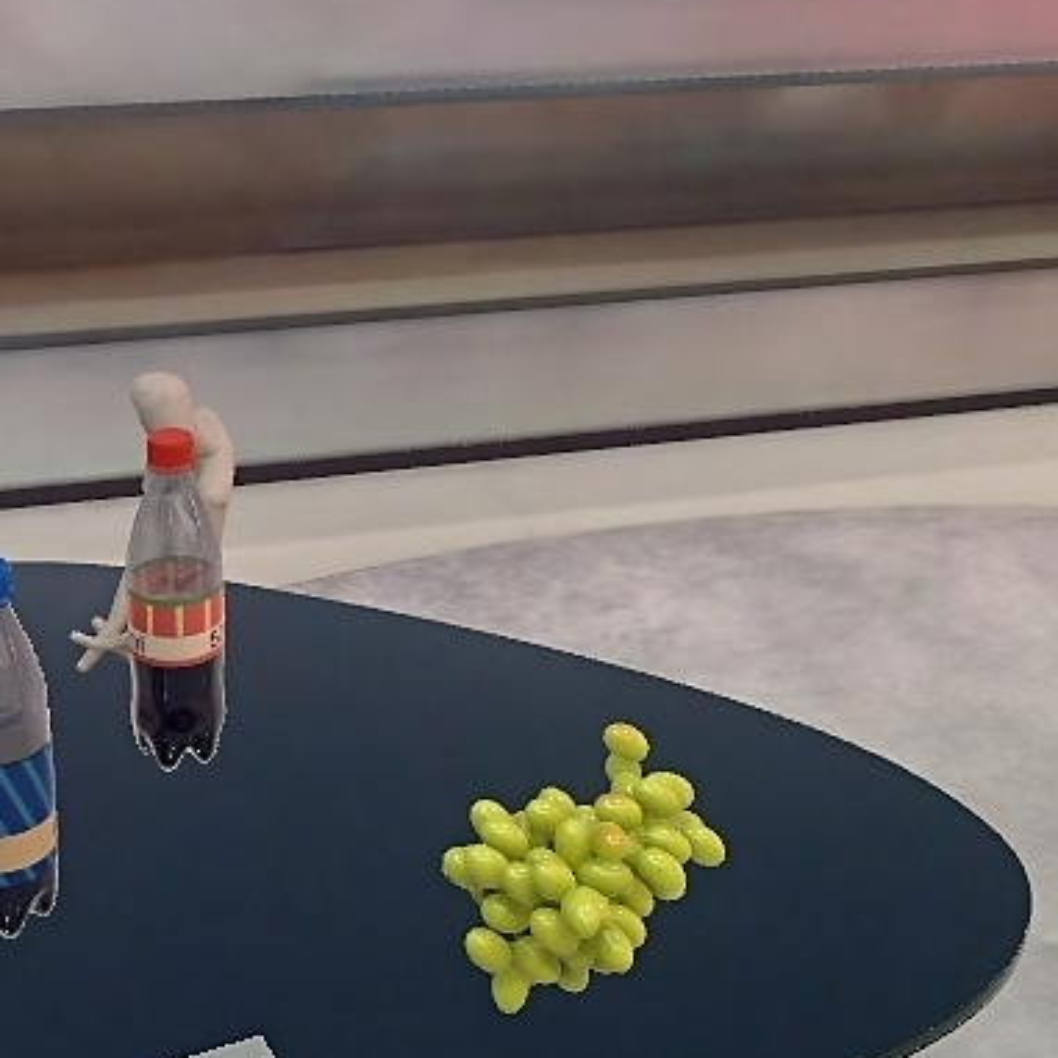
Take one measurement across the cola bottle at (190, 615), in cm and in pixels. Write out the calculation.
Physical size: about 6.3 cm
Endpoints: (128, 618), (224, 614)
Size in pixels = sqrt((224 - 128)^2 + (618 - 614)^2) = 96 px
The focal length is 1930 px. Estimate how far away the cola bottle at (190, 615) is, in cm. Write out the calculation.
Depth = focal length * physical size / size in pixels = 1930 * 6.3 / 96 = 126.7 cm
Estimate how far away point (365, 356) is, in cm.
260.5
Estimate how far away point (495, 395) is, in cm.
268.3
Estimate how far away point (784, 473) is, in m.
2.702
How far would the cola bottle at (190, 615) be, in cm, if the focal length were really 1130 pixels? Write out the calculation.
Depth = focal length * physical size / size in pixels = 1130 * 6.3 / 96 = 74.2 cm
